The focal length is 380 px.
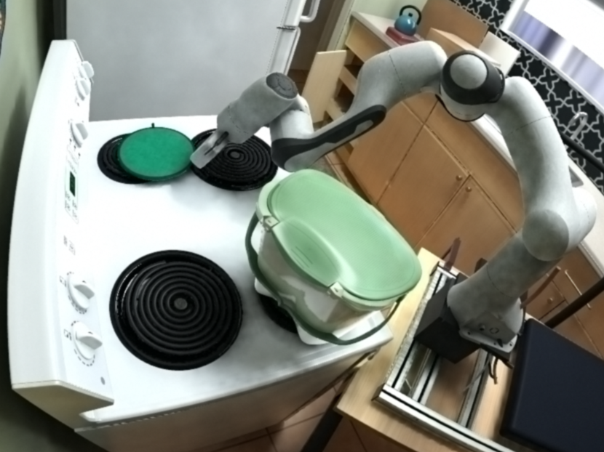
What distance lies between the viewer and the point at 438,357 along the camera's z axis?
896mm

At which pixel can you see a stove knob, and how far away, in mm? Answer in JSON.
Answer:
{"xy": [81, 339], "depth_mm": 381}

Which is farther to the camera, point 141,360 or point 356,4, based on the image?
point 356,4

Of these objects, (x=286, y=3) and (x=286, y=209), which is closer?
(x=286, y=209)

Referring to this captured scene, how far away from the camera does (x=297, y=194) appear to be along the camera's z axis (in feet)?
1.930

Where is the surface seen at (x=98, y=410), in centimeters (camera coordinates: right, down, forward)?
(-32.0, 30.0, 49.2)

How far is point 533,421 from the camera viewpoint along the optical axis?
0.759m

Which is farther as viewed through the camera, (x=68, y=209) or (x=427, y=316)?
(x=427, y=316)

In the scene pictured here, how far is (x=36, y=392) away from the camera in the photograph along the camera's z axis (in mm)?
305

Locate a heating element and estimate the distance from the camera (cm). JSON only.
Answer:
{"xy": [183, 305], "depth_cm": 65.6}

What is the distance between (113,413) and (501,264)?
30.10 inches

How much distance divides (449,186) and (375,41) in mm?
973

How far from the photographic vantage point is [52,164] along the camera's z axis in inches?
18.50

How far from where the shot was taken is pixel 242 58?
116.1cm

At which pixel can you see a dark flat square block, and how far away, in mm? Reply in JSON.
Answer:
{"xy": [579, 421], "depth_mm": 766}

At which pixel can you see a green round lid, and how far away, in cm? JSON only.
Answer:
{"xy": [145, 148], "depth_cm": 84.9}

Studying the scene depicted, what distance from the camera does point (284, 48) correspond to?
1195 mm

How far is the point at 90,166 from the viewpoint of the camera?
79.7 centimetres

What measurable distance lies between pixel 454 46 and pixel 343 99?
3.408 ft

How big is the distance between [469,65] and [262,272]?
516 millimetres

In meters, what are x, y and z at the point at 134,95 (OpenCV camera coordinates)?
(-0.551, -0.418, 1.101)
